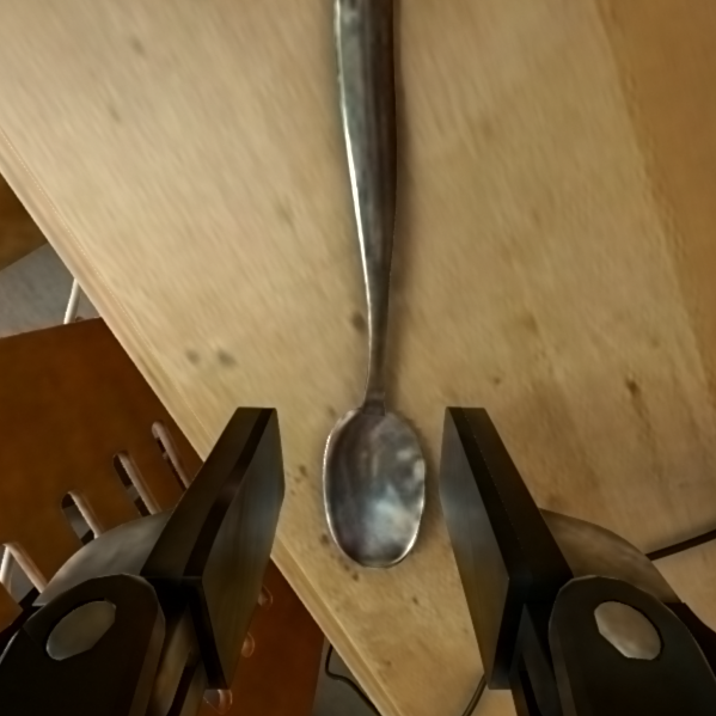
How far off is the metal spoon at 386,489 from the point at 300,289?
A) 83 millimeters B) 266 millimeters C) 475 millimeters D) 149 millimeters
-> A
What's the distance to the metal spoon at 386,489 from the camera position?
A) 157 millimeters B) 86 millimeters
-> A
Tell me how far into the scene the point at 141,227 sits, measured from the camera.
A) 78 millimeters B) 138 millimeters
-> B
